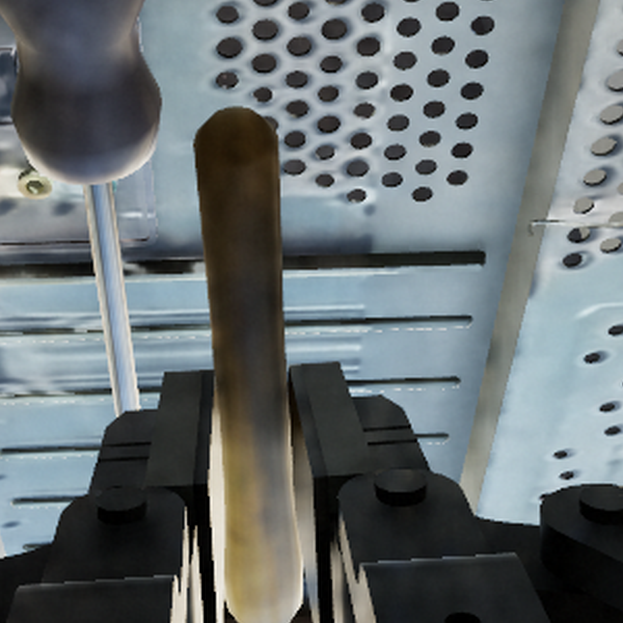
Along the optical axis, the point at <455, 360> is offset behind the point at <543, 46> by 62 mm.
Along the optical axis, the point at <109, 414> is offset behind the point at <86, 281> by 37 mm.
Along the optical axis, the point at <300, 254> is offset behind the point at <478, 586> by 130 mm.
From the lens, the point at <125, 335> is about 209 mm away.
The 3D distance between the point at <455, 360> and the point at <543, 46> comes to 81 mm.
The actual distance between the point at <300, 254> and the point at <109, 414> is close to 63 mm.
